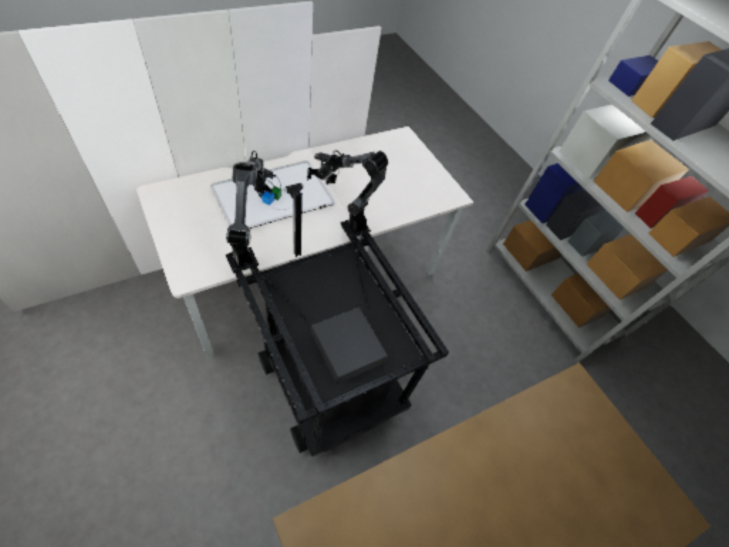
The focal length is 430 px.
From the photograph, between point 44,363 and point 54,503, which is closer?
point 54,503

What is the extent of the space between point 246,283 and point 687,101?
2.068m

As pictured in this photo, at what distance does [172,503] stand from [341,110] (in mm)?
2302

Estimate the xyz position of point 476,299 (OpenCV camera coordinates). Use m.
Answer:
(0.796, 0.185, 3.053)

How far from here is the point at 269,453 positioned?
224.4 centimetres

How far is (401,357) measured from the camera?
182.8cm

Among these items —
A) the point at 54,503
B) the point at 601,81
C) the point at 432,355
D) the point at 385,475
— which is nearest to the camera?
the point at 385,475

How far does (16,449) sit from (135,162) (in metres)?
1.581

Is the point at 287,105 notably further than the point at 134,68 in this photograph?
Yes

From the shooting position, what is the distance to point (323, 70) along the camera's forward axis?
2295mm

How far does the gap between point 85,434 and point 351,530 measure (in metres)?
1.597

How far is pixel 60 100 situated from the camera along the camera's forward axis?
179.9 cm

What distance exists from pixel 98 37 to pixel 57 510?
2.121 metres

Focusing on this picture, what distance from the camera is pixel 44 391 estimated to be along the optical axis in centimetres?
227.7

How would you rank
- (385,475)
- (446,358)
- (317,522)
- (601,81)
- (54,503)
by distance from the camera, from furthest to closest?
(446,358), (601,81), (54,503), (385,475), (317,522)

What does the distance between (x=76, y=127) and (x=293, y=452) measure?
188.5 centimetres

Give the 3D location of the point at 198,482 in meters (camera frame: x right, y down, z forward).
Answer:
(-0.851, 1.070, 2.115)

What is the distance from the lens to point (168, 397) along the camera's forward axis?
7.710 feet

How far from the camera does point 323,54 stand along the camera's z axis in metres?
2.229

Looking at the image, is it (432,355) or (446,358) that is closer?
(432,355)

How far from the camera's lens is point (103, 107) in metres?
1.900

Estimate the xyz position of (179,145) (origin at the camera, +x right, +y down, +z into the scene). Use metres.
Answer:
(-0.949, -0.654, 2.215)

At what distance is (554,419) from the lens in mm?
1809
